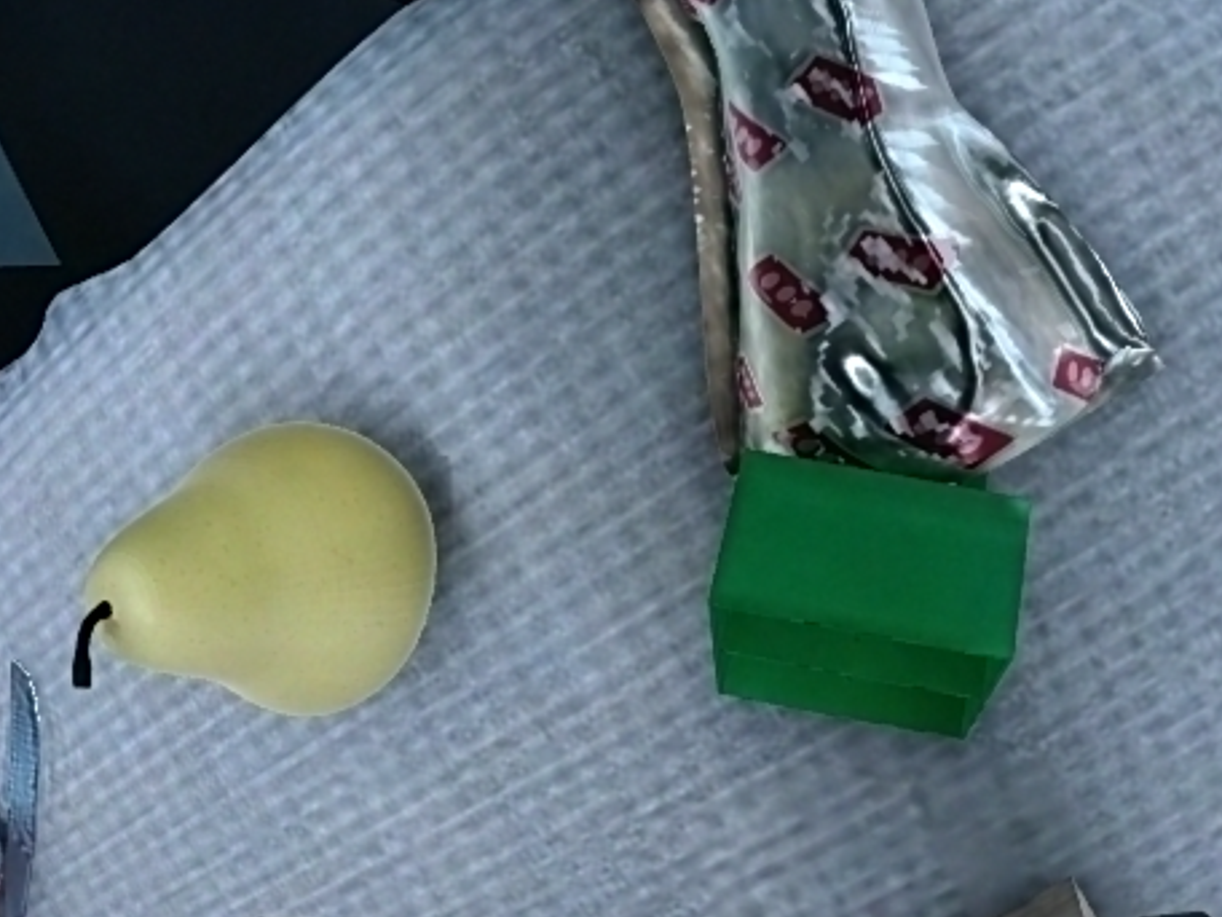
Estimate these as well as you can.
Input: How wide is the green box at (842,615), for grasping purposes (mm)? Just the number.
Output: 63
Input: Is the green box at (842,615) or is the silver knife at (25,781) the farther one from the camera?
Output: silver knife
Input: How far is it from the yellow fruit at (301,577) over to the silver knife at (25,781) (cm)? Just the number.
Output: 19.8
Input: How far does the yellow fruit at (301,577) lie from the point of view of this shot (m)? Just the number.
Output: 0.252
